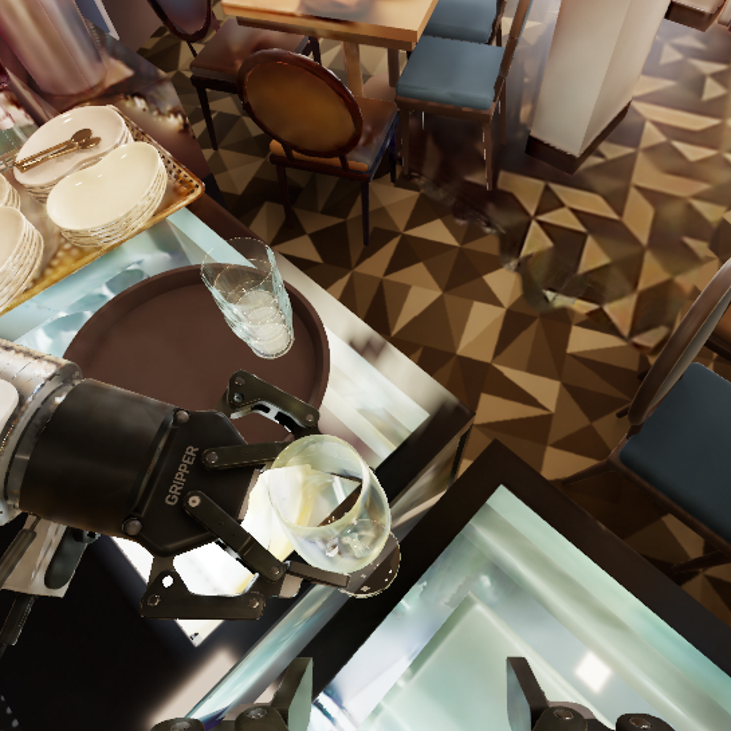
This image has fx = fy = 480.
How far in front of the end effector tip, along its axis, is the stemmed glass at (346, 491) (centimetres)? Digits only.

14.2

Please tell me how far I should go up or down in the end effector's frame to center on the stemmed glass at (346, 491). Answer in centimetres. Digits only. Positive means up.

5.7

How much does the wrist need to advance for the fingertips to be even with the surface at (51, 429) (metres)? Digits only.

0.032

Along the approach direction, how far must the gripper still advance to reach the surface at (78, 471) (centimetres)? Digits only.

3.6

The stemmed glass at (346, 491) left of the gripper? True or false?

true

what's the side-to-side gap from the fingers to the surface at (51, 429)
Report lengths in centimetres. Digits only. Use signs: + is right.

-16.5

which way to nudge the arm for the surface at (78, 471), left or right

left

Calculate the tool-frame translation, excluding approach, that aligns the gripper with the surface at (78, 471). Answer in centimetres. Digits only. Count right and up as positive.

(-15.4, 7.5)

